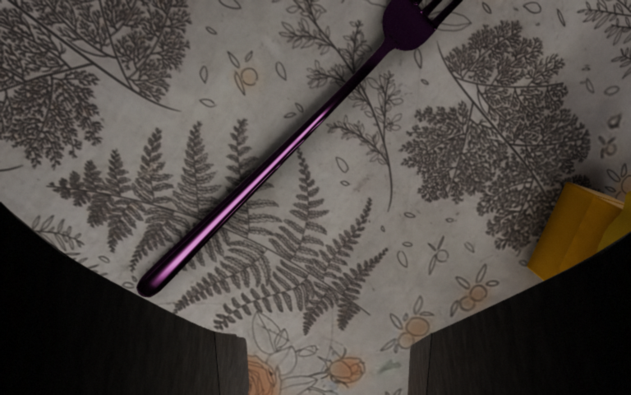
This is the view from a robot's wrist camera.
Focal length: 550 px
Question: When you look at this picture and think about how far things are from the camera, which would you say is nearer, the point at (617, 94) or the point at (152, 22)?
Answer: The point at (152, 22)

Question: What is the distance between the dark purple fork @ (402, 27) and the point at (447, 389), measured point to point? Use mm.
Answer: 200 mm

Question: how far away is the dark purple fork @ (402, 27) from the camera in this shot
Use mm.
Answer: 242 mm

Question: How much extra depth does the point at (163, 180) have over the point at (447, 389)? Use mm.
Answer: 183 mm

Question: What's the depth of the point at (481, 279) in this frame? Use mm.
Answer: 292 mm

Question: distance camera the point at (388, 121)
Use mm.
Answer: 258 mm

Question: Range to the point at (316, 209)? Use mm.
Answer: 266 mm

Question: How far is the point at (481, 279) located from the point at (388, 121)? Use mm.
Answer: 102 mm

